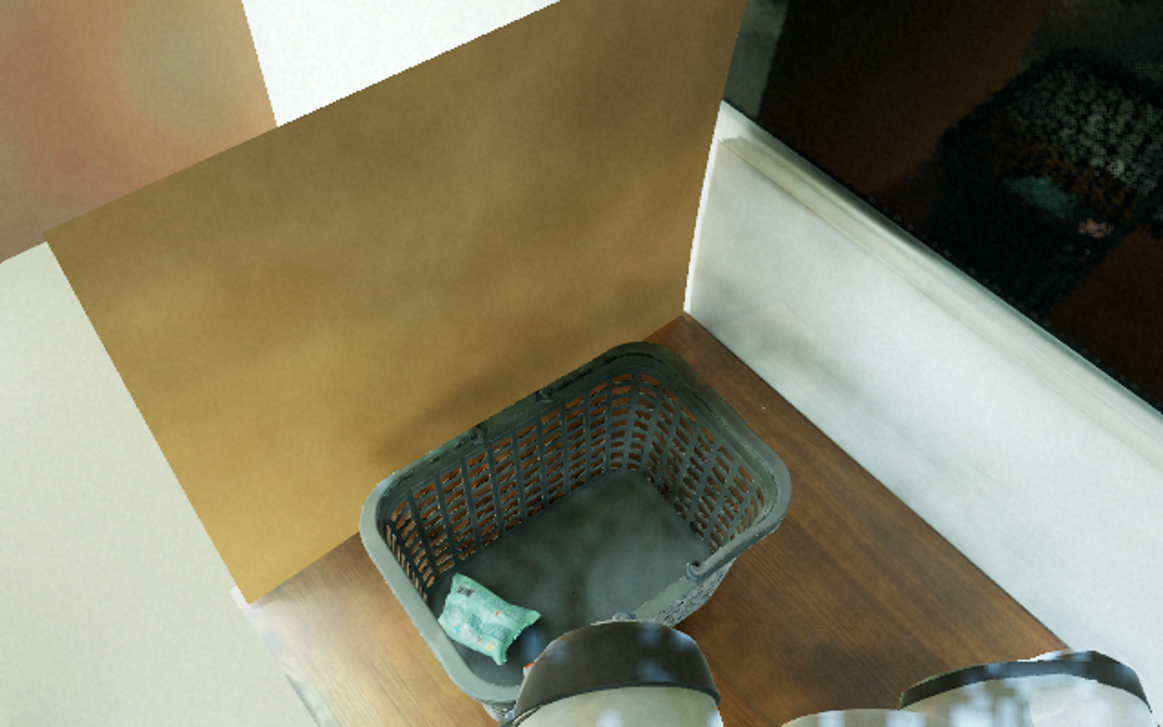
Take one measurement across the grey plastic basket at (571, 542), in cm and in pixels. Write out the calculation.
Physical size ≈ 43.7 cm
Edge pixels: (412, 619), (747, 425)
Size in pixels = √((747 − 412)² + (619 − 425)²) = 387 px
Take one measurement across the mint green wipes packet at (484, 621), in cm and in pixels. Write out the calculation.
Physical size ≈ 10.4 cm
Edge pixels: (445, 602), (516, 637)
Size in pixels = √((516 − 445)² + (637 − 602)²) = 79 px
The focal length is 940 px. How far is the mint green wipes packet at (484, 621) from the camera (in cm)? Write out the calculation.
Depth = focal length × physical size ÷ size in pixels = 940 × 10.4 ÷ 79 = 123.7 cm
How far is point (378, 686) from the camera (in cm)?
119.2
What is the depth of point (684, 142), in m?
1.242
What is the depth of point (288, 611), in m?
1.247
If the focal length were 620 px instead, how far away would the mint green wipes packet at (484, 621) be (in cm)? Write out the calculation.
Depth = focal length × physical size ÷ size in pixels = 620 × 10.4 ÷ 79 = 81.6 cm
